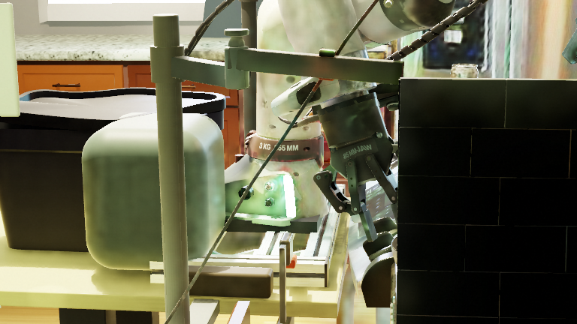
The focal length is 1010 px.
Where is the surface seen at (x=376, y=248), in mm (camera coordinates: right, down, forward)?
(126, 125, 1456)

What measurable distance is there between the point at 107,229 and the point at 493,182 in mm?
737

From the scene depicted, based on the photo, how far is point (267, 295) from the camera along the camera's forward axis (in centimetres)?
150.4

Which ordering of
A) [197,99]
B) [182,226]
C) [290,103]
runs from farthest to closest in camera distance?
[197,99] > [182,226] > [290,103]

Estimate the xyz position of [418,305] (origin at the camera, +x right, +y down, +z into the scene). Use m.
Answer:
(0.135, 0.150, 1.053)

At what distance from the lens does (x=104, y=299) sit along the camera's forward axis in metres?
1.537

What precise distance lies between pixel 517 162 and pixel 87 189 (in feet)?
2.549

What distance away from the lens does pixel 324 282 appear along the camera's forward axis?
1.551 m

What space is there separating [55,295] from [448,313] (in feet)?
2.361

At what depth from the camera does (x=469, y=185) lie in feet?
3.340

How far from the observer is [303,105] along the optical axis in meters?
1.181

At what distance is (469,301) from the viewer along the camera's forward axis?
1.046 m

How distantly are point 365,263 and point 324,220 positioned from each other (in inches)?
14.15

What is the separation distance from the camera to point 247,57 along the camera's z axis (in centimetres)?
115.6

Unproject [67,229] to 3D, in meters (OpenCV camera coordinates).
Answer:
(-0.377, 0.116, 1.725)

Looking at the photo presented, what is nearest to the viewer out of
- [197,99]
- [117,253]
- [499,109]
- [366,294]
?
[499,109]

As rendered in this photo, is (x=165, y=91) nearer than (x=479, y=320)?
No

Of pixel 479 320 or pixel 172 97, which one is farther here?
pixel 172 97

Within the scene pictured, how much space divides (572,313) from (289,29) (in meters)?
0.471

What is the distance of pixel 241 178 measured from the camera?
1735 mm

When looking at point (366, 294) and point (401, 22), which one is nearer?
point (401, 22)

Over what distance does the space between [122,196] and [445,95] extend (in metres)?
0.693

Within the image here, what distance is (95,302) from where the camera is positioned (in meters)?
1.540
